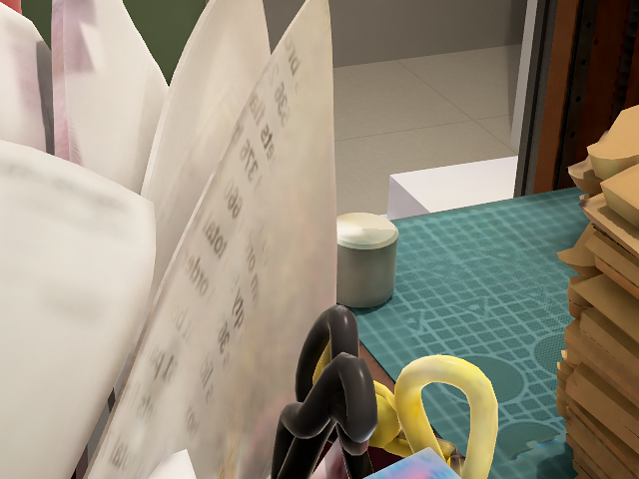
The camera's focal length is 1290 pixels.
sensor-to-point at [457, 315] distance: 71 cm.
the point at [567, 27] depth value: 130 cm.
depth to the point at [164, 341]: 30 cm.
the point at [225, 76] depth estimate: 38 cm.
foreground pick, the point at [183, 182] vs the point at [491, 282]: The point at [183, 182].
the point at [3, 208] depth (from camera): 28 cm.
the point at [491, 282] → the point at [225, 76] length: 39 cm.
